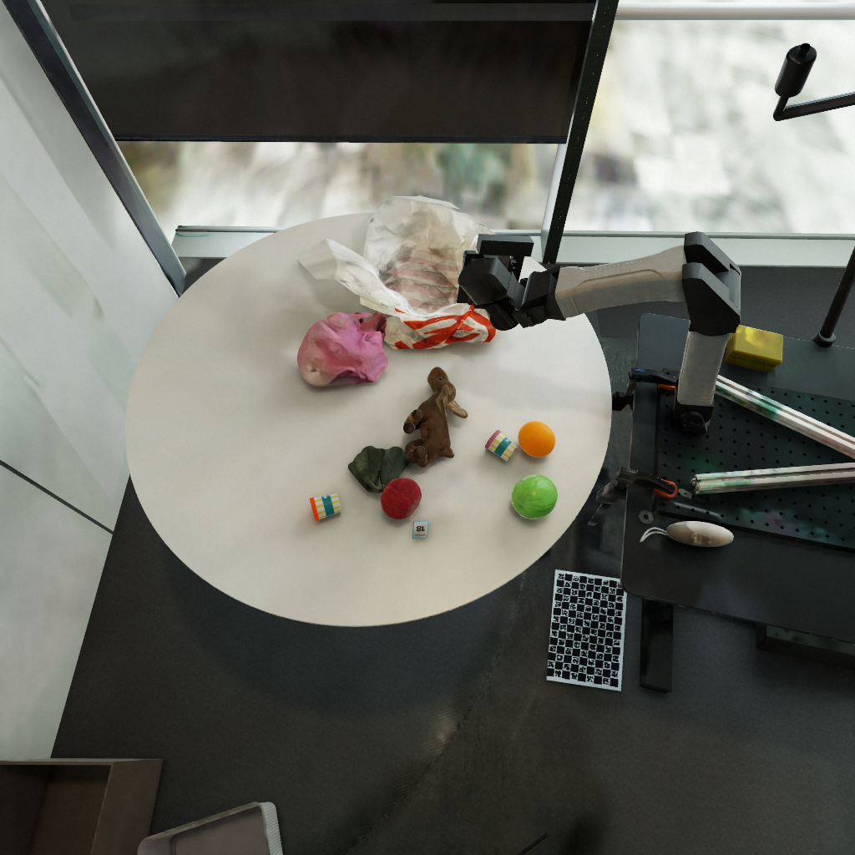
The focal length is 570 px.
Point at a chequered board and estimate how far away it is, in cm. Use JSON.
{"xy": [584, 638], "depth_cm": 167.0}
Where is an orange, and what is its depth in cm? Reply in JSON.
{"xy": [529, 439], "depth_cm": 106.0}
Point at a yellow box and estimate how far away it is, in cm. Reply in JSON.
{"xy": [766, 344], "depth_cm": 112.3}
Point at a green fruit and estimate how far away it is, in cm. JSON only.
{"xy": [533, 498], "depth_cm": 99.0}
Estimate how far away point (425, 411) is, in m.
1.092
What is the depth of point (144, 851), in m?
1.331
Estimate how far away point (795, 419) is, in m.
1.053
